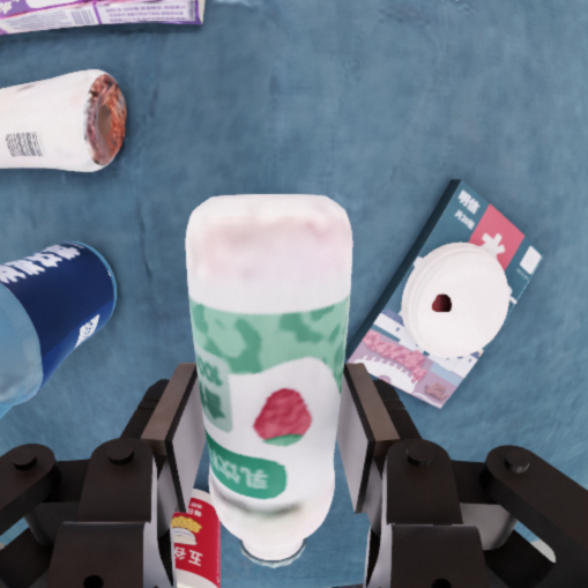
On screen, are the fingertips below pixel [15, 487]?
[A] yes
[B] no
[B]
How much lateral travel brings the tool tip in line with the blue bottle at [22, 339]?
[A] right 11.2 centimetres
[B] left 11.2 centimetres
[B]
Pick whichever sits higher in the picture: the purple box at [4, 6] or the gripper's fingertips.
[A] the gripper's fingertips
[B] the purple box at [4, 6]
[B]
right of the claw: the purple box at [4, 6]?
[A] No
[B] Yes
[A]
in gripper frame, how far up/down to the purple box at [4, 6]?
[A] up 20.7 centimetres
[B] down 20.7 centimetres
[A]
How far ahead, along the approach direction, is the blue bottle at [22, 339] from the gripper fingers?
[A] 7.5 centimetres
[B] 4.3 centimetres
[B]
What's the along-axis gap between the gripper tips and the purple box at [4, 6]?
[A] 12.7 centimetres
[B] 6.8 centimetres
[A]
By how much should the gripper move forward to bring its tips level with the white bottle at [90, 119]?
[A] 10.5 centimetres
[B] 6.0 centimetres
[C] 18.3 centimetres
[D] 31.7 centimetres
[A]
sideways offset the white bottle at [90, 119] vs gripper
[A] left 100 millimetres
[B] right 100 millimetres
[A]
